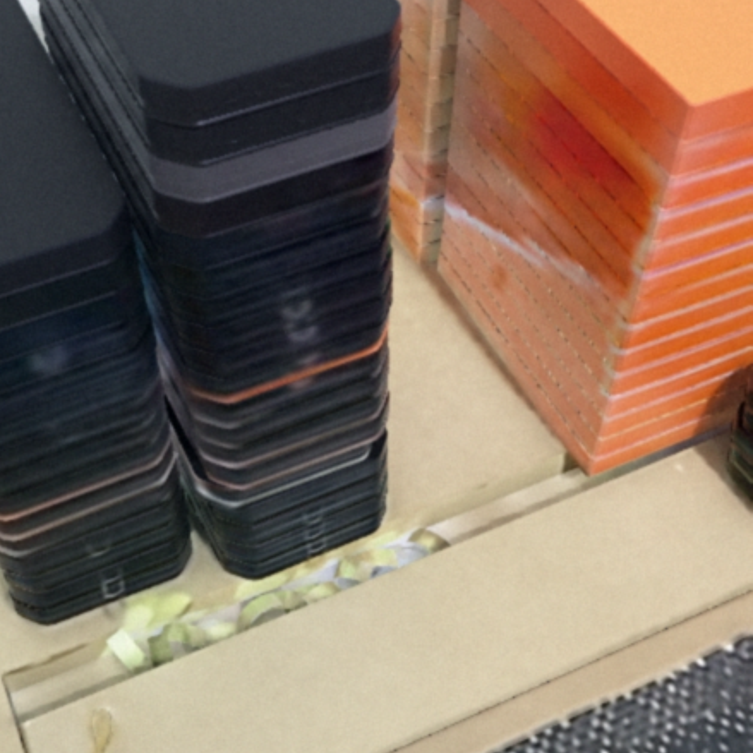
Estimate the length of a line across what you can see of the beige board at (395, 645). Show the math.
Physical size ≈ 7.8 cm
Endpoints: (368, 579), (432, 733)
Size in the image = √((432 − 368)² + (733 − 579)²) = 167 px
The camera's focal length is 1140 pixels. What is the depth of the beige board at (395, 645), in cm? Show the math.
Distance = focal length × physical size / size in the image = 1140 × 7.8 / 167 = 53.2 cm
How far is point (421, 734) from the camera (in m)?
0.484
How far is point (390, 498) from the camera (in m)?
0.561
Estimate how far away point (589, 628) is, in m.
0.513
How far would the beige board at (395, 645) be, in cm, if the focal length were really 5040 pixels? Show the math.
Distance = focal length × physical size / size in the image = 5040 × 7.8 / 167 = 235.4 cm
